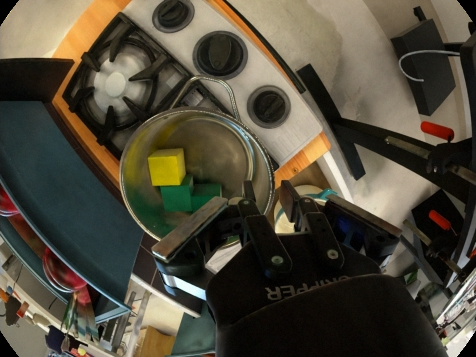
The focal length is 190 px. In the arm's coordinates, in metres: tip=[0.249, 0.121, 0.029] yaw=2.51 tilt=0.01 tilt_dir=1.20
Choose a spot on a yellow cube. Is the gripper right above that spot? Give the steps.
Yellow cube: pixel (173, 161)
Going straight down, the gripper lands at: (256, 164)
Offset right in the picture ≈ -0.084 m
Offset up in the picture ≈ 0.023 m
Picture right, in the arm's axes = (cos(yaw), sin(yaw)) = (cos(2.51), sin(2.51)) = (-0.807, 0.590)
Picture up, in the arm's axes = (-sin(yaw), cos(yaw)) = (-0.590, -0.807)
Move = offset right × picture right + offset up × picture up = -0.084 × (-0.807, 0.590) + 0.023 × (-0.590, -0.807) = (0.054, -0.068) m
Target = tip + move = (0.249, 0.121) + (0.054, -0.068) = (0.303, 0.053) m
Distance to move = √(0.054² + (-0.068)²) = 0.087 m
Lined up (within 0.02 m)? 0.087 ≥ 0.02, so no
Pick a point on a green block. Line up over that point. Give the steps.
Green block: pixel (174, 196)
Going straight down, the gripper lands at: (256, 164)
Offset right in the picture ≈ -0.088 m
Offset up in the picture ≈ -0.014 m
Picture right, in the arm's axes = (cos(yaw), sin(yaw)) = (cos(2.51), sin(2.51)) = (-0.807, 0.590)
Picture up, in the arm's axes = (-sin(yaw), cos(yaw)) = (-0.590, -0.807)
Move = offset right × picture right + offset up × picture up = -0.088 × (-0.807, 0.590) + (-0.014) × (-0.590, -0.807) = (0.079, -0.041) m
Target = tip + move = (0.249, 0.121) + (0.079, -0.041) = (0.328, 0.080) m
Distance to move = √(0.079² + (-0.041)²) = 0.089 m
Already lined up (within 0.02 m)? 0.089 ≥ 0.02, so no
